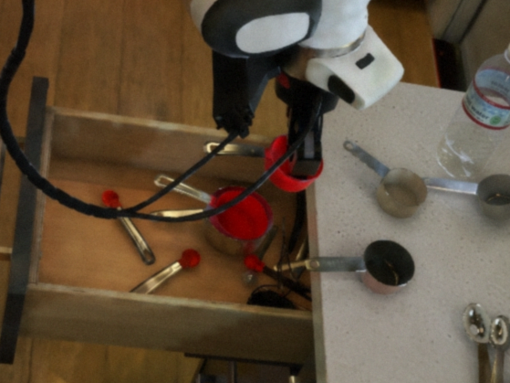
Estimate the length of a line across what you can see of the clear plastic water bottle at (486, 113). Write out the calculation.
Real size ≈ 6.4 cm
Edge pixels: (461, 100), (509, 126)
Size in pixels = √((509 - 461)² + (126 - 100)²) = 55 px
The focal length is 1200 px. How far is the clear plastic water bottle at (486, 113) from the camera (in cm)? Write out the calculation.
Distance from the camera = focal length × real size / size in pixels = 1200 × 6.4 / 55 = 139.6 cm
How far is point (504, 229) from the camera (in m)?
1.446
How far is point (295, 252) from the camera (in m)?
1.534
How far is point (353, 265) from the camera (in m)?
1.314
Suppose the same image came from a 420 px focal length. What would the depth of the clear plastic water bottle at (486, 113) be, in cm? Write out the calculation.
Distance from the camera = focal length × real size / size in pixels = 420 × 6.4 / 55 = 48.9 cm
